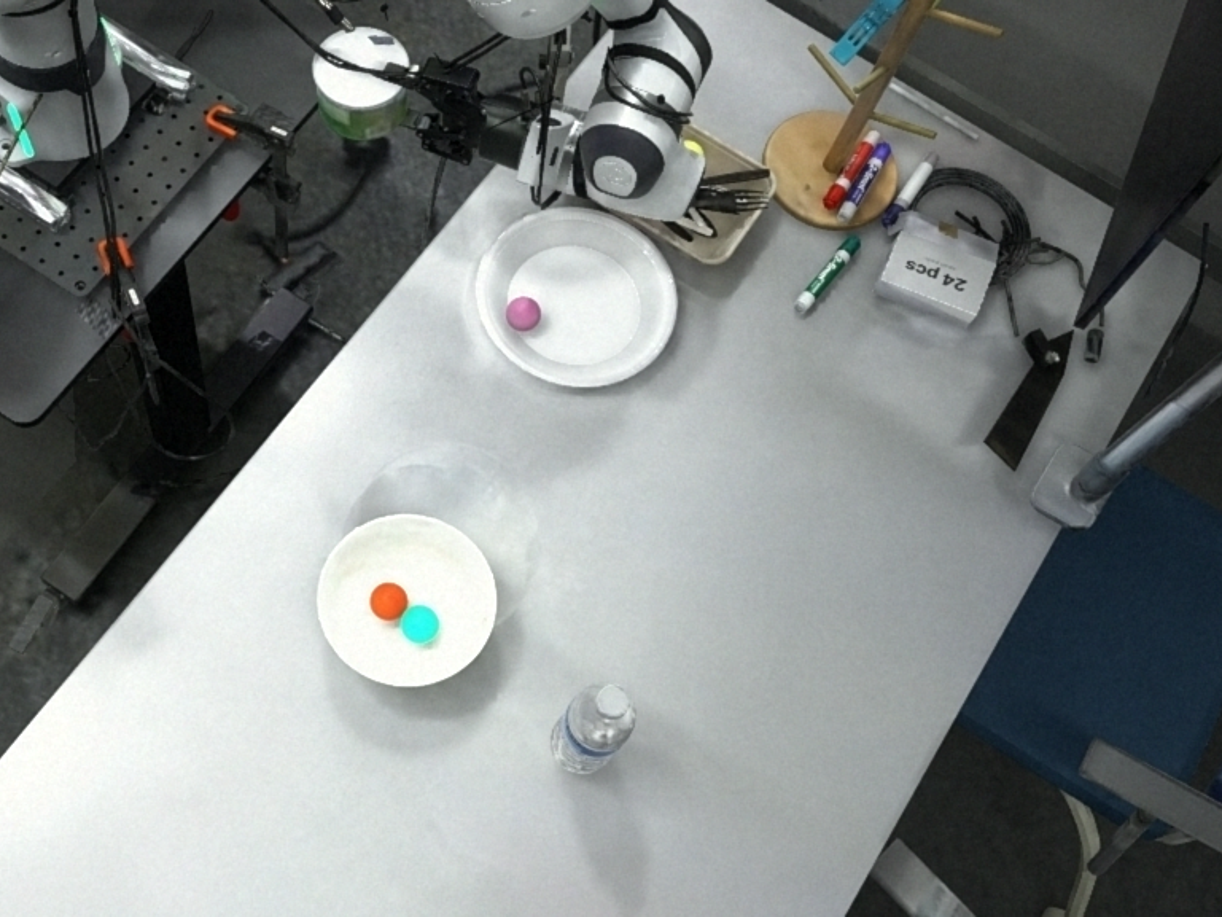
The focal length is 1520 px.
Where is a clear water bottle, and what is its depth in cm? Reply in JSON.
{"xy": [584, 747], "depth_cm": 141.1}
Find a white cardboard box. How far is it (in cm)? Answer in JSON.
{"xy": [950, 292], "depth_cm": 174.7}
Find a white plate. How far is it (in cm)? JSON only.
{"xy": [608, 336], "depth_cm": 171.9}
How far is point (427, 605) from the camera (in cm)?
157.1
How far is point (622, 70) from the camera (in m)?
1.507
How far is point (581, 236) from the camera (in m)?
1.757
